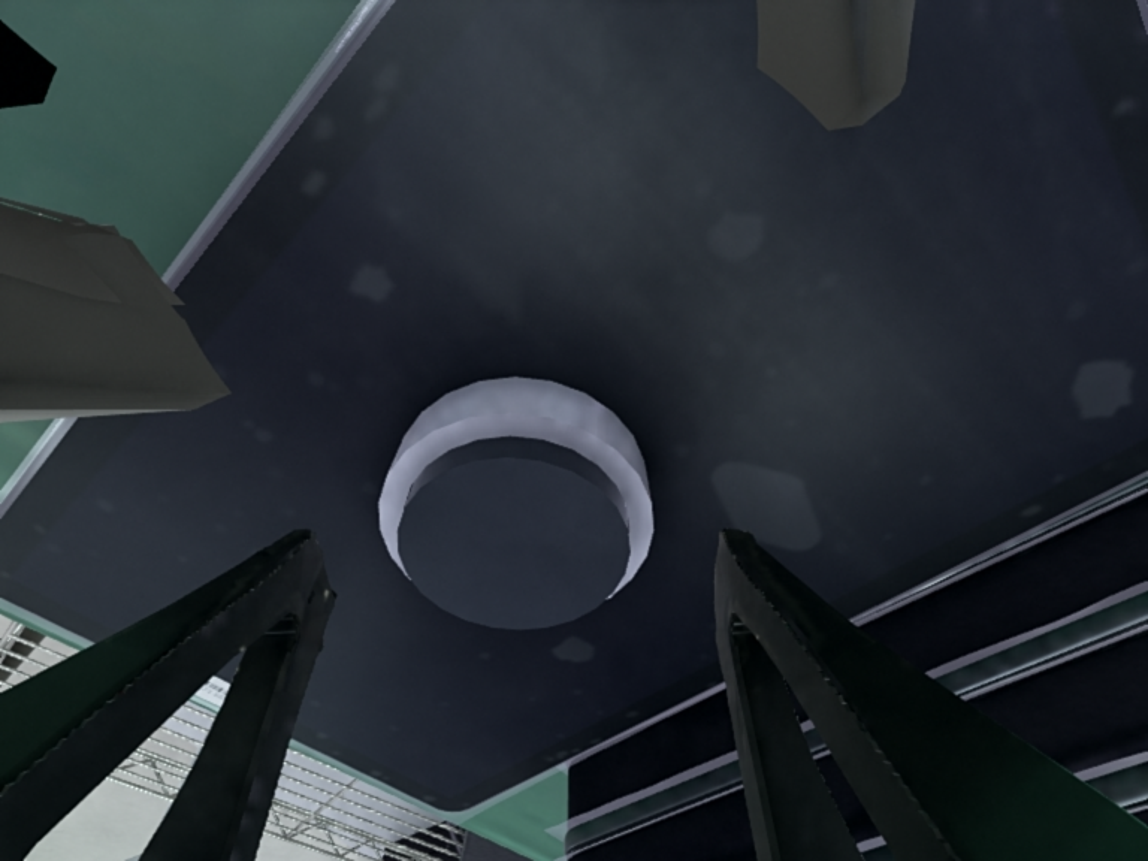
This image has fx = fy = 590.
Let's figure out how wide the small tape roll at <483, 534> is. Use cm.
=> 5.0 centimeters
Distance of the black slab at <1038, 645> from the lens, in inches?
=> 5.8 inches
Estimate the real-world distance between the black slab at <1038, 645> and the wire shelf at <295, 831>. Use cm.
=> 66.6 centimeters
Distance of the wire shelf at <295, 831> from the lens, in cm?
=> 57.6 centimeters
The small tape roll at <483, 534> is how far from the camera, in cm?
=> 10.5 centimeters
